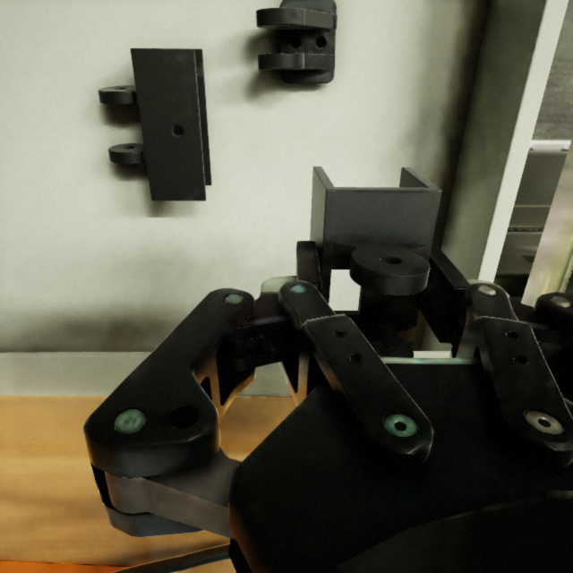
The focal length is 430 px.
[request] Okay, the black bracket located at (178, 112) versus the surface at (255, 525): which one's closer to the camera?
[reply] surface at (255, 525)
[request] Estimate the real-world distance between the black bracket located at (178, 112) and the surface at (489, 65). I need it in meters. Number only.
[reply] 0.169
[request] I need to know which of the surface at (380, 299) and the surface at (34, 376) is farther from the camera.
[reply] surface at (34, 376)
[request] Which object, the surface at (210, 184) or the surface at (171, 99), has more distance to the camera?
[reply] surface at (210, 184)
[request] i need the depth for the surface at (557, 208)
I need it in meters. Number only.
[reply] 0.270
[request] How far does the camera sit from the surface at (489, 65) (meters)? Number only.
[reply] 0.236
